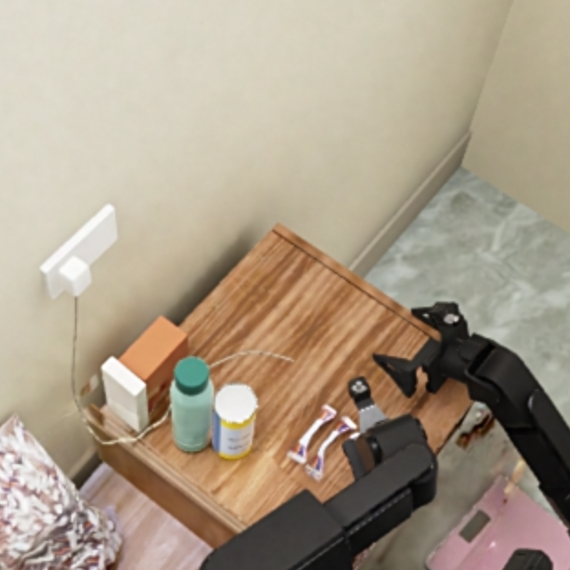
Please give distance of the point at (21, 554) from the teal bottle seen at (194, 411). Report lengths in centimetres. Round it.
30 centimeters
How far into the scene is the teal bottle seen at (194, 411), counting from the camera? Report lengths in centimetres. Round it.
143 centimeters
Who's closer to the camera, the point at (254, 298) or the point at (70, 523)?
The point at (70, 523)
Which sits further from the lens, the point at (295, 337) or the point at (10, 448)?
The point at (295, 337)
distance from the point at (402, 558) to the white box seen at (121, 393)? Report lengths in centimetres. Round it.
108 centimeters
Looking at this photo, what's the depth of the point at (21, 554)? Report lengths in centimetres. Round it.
145 centimeters
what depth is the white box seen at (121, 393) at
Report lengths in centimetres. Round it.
149 centimeters
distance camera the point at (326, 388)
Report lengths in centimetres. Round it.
162 centimeters
